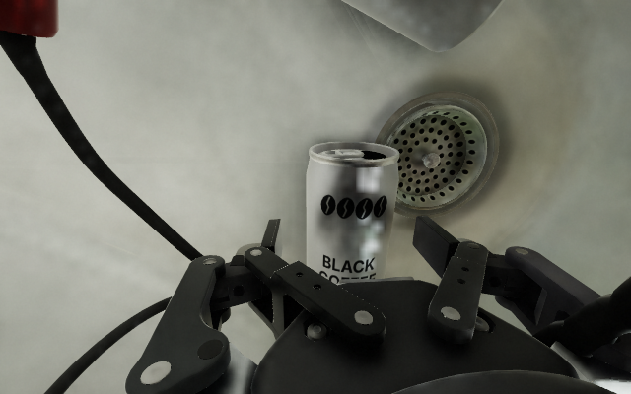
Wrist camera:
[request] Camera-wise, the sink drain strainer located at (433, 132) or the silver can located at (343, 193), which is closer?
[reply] silver can
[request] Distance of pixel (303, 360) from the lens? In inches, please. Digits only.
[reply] 2.5
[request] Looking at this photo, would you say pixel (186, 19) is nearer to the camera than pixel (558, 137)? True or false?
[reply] true
